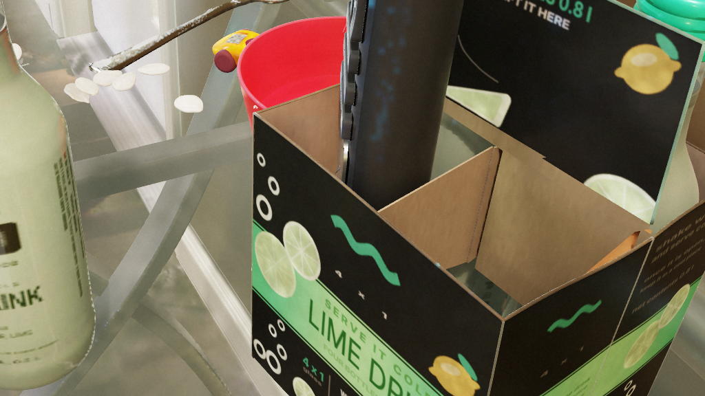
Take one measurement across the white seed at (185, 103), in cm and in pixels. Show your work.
True span ≈ 1.6 cm
Opposite edges: (174, 103), (203, 103)
Apparent span = 203 - 174 = 29 px
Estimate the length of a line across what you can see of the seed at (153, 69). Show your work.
True span ≈ 1.8 cm
Opposite edges: (137, 71), (170, 67)
Apparent span = sqrt((170 - 137)^2 + (71 - 67)^2) = 33 px
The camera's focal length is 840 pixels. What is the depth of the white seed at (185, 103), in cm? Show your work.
Depth = focal length * true span / apparent span = 840 * 1.6 / 29 = 46.3 cm
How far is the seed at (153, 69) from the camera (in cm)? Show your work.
Depth = focal length * true span / apparent span = 840 * 1.8 / 33 = 45.8 cm
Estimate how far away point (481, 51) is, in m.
0.25
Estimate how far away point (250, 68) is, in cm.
42.4
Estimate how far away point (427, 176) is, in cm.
25.0
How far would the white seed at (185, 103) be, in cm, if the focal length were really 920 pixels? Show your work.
Depth = focal length * true span / apparent span = 920 * 1.6 / 29 = 50.8 cm
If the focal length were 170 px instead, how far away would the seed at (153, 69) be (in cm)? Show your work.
Depth = focal length * true span / apparent span = 170 * 1.8 / 33 = 9.3 cm
